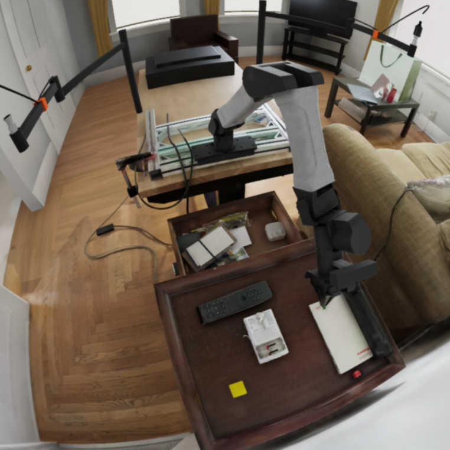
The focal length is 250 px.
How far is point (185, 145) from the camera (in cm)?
80.0
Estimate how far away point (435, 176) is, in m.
1.252
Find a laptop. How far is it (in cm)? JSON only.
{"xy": [366, 94], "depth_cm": 181.0}
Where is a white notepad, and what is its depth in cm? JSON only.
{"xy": [348, 352], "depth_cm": 51.4}
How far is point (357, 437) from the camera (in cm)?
29.0
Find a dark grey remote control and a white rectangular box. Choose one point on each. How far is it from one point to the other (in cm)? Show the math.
Dark grey remote control: at (257, 290), depth ≈ 58.9 cm
White rectangular box: at (266, 339), depth ≈ 51.0 cm
Difference across the image ≈ 9.2 cm
Depth difference = 58.9 - 51.0 = 7.9 cm
Straight-line distance = sqrt(difference across the image^2 + depth difference^2) = sqrt(9.2^2 + 7.9^2) = 12.1 cm
